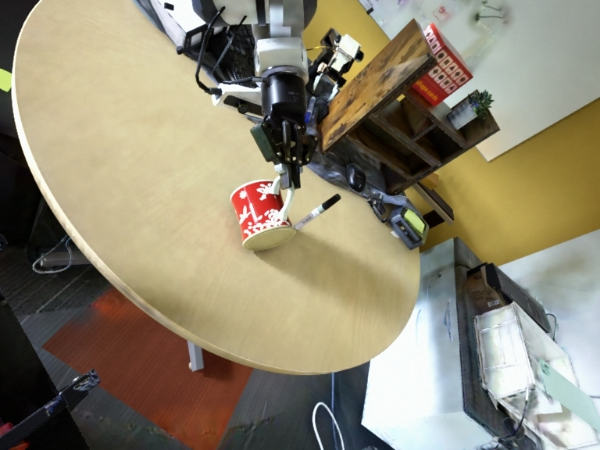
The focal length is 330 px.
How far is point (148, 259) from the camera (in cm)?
46.5
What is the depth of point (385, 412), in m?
1.35
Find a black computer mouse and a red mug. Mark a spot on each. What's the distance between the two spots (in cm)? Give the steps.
Black computer mouse: at (354, 173), depth ≈ 93.2 cm
Red mug: at (262, 201), depth ≈ 54.7 cm
Difference across the image ≈ 24.0 cm
Depth difference = 93.2 - 54.7 = 38.5 cm
Total distance = √(difference across the image² + depth difference²) = √(24.0² + 38.5²) = 45.4 cm
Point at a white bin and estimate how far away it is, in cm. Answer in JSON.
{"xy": [502, 350], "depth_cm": 123.4}
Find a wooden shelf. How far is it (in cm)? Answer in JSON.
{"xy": [365, 114], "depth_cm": 81.1}
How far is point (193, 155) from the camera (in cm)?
61.0
